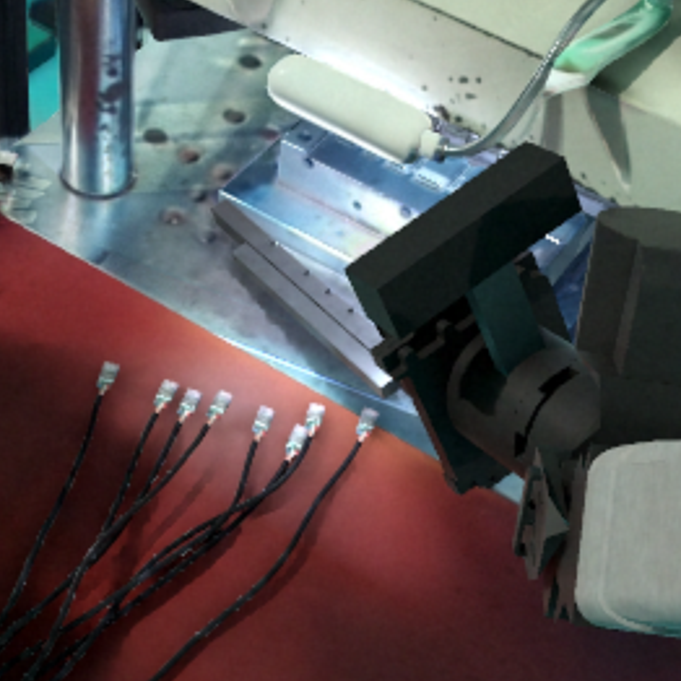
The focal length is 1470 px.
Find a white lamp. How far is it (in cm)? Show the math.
Pixel: (302, 84)
Edge pixels: (345, 139), (371, 86)
Apparent size = sqrt((371 - 345)^2 + (139 - 86)^2) = 59 px
True size ≈ 2.7 cm
Depth = focal length * true size / apparent size = 1470 * 2.7 / 59 = 67.3 cm
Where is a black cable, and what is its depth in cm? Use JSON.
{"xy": [261, 424], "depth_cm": 76.2}
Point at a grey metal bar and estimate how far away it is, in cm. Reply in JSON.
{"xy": [326, 326], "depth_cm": 77.7}
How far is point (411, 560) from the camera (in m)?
0.719
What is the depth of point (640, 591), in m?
0.409
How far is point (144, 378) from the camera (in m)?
0.780
